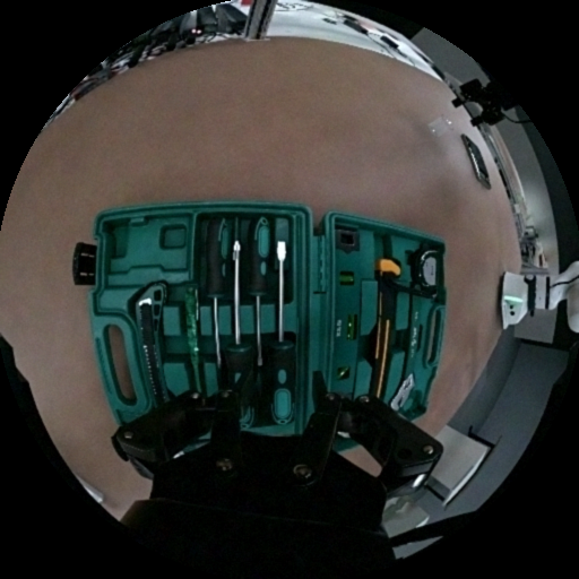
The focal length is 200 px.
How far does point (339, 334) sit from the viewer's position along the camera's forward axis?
224 millimetres

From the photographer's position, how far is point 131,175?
0.589 ft

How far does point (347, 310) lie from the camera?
22.6 centimetres

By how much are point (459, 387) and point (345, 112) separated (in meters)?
0.74

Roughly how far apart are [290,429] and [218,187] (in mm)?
308

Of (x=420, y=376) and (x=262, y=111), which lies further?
(x=420, y=376)

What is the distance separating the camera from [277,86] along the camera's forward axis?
22.6cm

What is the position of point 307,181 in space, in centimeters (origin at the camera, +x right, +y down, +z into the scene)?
(2.3, -14.5, 24.6)

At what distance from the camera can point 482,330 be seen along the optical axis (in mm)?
421

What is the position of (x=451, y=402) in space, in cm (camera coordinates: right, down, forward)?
(46.9, 32.5, 39.0)

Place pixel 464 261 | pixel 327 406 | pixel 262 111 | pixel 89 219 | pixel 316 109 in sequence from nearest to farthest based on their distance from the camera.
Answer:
pixel 327 406 → pixel 89 219 → pixel 262 111 → pixel 316 109 → pixel 464 261

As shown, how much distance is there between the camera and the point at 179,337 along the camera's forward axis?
0.633 ft

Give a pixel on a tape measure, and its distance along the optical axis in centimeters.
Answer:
(417,261), 25.9 centimeters

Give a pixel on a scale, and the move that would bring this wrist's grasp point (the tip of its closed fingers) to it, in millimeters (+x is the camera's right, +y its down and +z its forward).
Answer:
[476, 165], offset (654, -501, 244)

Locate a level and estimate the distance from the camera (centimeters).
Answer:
(345, 345), 22.7 centimeters

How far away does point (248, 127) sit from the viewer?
0.22m

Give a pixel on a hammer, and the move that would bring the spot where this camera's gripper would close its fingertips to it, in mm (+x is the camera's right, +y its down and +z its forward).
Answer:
(385, 320), offset (131, -30, 97)

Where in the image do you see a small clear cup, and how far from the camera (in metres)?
(437, 124), 0.303 metres

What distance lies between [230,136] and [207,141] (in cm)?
3.2

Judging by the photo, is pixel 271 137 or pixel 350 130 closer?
pixel 271 137

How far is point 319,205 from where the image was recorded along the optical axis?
25.1 centimetres

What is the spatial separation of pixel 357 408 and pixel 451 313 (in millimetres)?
417
